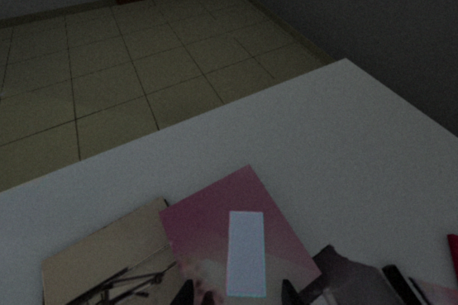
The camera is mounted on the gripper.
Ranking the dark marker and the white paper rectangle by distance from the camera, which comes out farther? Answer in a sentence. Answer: The dark marker sits farther back.
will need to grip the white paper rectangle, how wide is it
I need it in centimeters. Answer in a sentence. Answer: It's about 2.5cm across.
